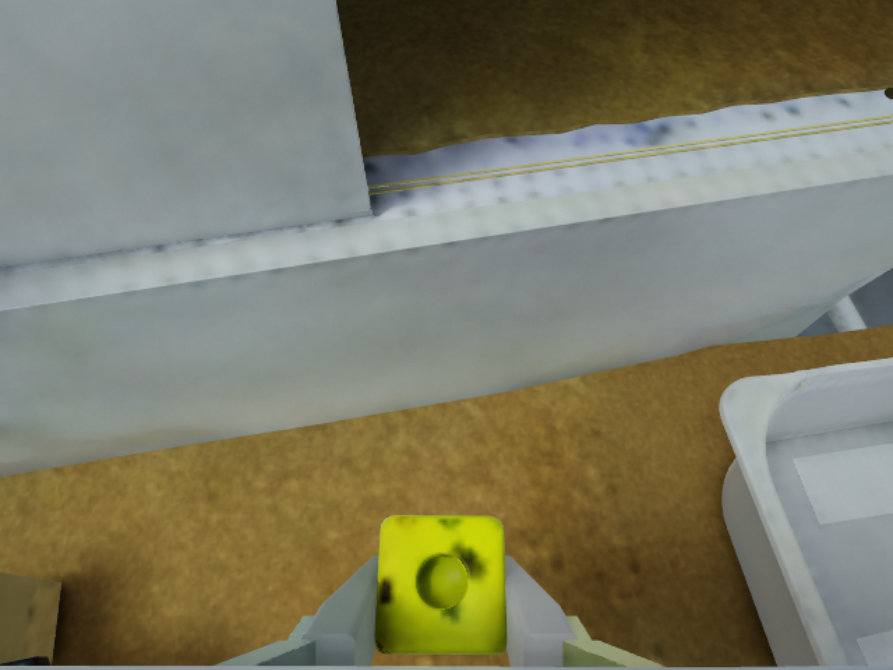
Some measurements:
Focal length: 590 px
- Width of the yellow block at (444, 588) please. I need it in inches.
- Probably around 1.4 in.
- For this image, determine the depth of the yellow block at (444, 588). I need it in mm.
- About 171 mm from the camera.
